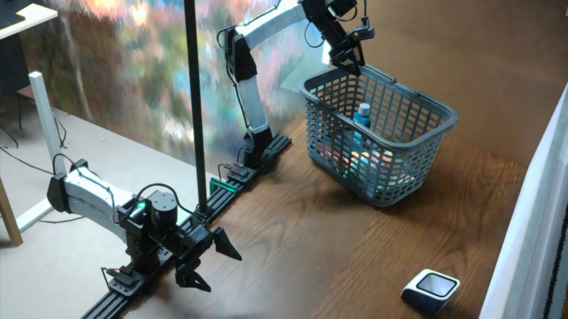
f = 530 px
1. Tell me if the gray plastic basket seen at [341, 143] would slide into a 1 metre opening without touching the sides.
yes
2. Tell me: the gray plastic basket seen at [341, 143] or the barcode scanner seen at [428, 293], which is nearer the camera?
the barcode scanner
